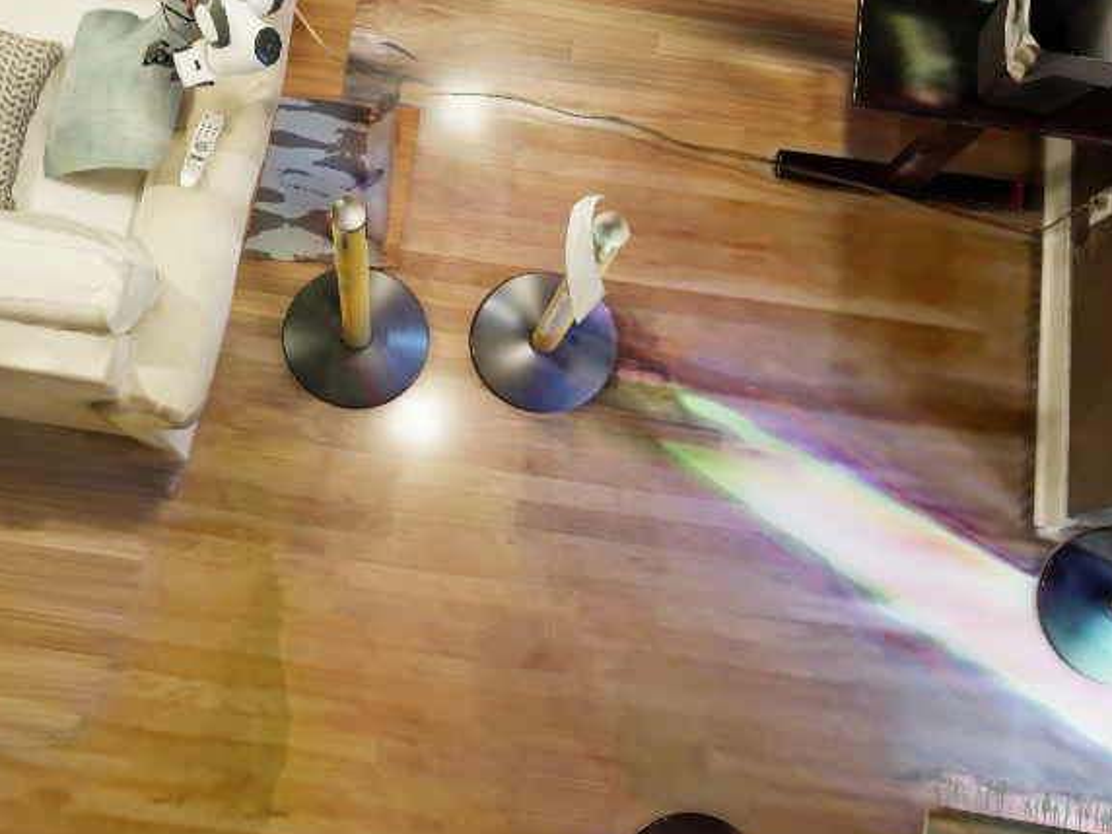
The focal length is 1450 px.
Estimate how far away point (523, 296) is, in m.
3.59
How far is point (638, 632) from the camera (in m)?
3.43
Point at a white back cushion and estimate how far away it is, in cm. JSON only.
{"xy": [49, 273], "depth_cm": 268.9}
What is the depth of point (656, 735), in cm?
336.6
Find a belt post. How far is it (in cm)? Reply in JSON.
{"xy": [553, 362], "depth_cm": 354.5}
